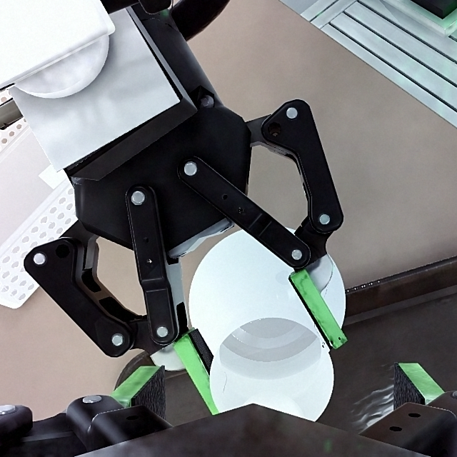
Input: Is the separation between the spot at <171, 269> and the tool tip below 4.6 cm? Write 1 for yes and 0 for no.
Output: 0
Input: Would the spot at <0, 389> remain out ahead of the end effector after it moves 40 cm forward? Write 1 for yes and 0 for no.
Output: 0
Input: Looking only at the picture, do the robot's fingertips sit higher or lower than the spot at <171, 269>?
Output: lower
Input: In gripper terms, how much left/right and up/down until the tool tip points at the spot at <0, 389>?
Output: left: 26.8 cm, down: 9.0 cm
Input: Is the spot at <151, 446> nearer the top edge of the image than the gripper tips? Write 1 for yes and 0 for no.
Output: 0
